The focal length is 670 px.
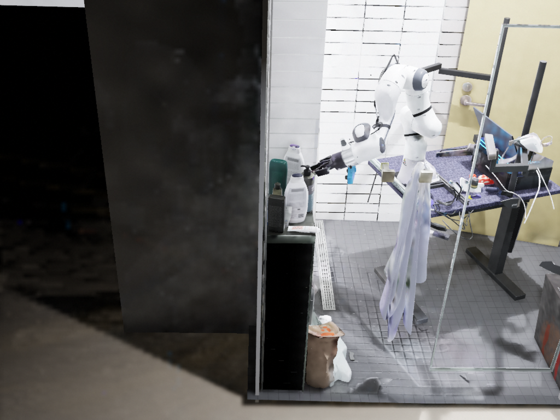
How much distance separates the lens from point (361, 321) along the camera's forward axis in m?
3.756

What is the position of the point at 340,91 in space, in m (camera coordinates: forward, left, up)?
(4.109, -0.374, 0.729)

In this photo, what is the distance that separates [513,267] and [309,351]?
1.689 meters

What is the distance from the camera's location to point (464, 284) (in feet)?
13.378

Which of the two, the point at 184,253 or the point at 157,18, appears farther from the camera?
the point at 184,253

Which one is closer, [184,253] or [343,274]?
[184,253]

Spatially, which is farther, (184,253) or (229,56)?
(184,253)

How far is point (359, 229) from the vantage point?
4.523 metres

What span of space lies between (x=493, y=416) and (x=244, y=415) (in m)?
1.216

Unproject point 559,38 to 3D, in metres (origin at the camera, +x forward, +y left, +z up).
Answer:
(3.769, -1.570, 0.964)

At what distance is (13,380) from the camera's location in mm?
3373

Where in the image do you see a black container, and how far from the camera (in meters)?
[279,214], 2.762 meters

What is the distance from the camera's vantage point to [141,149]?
3.086 metres

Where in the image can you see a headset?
[529, 139]

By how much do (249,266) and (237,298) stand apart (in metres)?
0.224

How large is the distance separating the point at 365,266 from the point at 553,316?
3.862ft

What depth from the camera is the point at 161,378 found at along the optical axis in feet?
11.213

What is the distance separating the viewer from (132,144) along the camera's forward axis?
3.070m

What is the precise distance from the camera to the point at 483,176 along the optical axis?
3515mm
